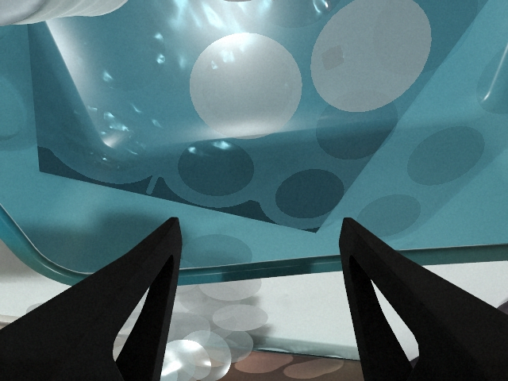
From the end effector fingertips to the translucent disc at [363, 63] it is 10.9 centimeters.
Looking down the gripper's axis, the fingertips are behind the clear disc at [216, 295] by 10.8 centimeters.
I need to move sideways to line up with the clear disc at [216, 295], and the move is 4.0 centimeters to the left.
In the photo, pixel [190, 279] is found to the left of the gripper.
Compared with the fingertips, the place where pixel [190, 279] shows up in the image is lower.
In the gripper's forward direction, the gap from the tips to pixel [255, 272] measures 1.3 centimeters.
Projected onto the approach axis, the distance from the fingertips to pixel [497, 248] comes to 1.4 centimeters.
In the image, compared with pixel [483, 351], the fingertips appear higher.
